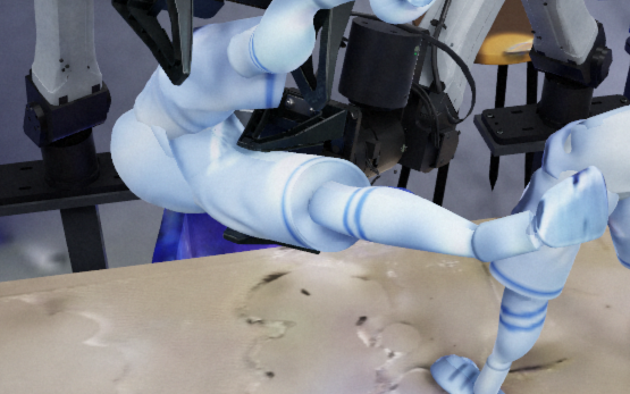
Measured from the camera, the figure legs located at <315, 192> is 62.3 centimetres away.
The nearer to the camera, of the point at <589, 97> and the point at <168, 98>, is the point at <168, 98>.
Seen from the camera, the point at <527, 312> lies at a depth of 82.8 centimetres.
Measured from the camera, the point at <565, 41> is 110.4 centimetres away.
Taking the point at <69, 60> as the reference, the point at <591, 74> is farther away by 16.7 centimetres.
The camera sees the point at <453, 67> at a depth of 84.9 centimetres.
